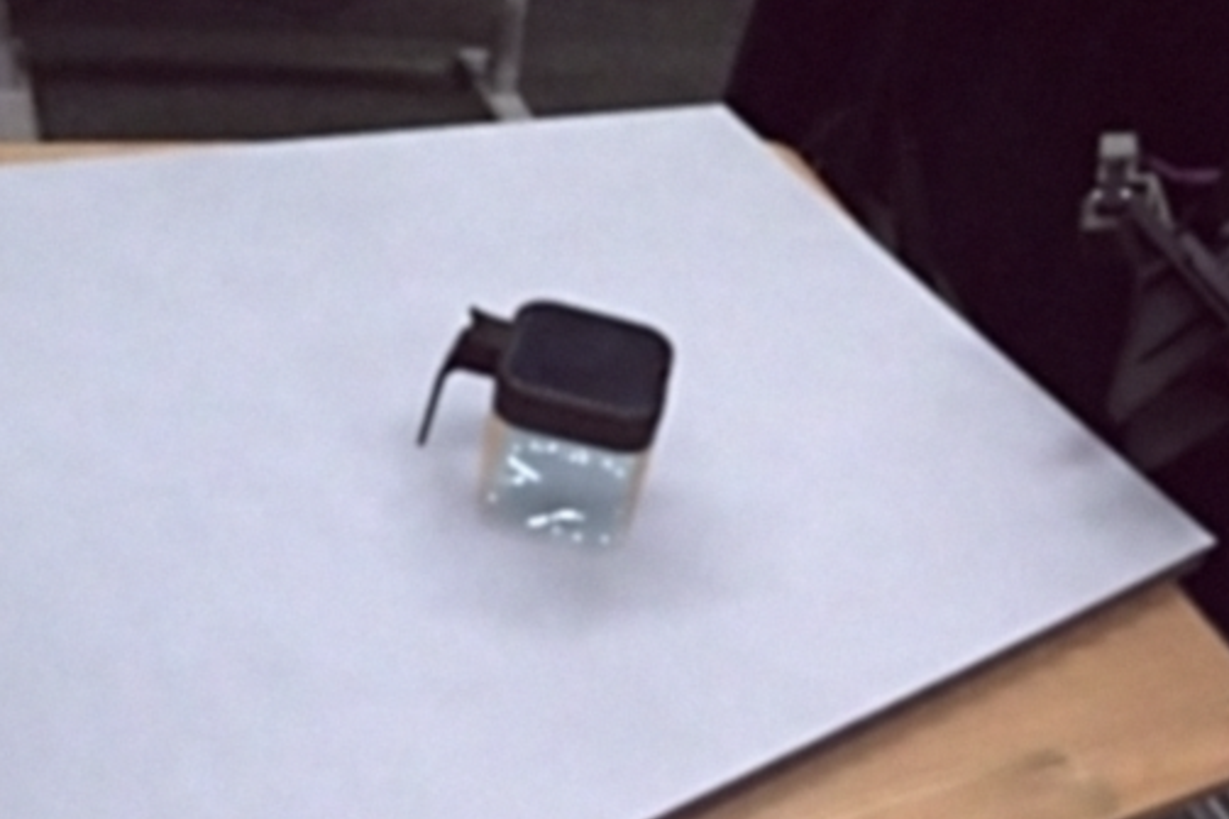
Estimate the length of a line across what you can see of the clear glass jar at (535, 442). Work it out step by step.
Real span ≈ 11.1 cm
Edge pixels: (509, 537), (575, 305)
Apparent span = √((575 - 509)² + (537 - 305)²) = 241 px
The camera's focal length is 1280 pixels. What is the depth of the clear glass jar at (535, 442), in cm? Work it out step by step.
Depth = focal length · real span / apparent span = 1280 · 11.1 / 241 = 59.0 cm
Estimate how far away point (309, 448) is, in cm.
61.0
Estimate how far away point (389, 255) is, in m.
0.734
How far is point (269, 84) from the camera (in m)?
2.130
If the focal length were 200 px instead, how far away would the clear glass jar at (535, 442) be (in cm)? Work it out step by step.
Depth = focal length · real span / apparent span = 200 · 11.1 / 241 = 9.2 cm
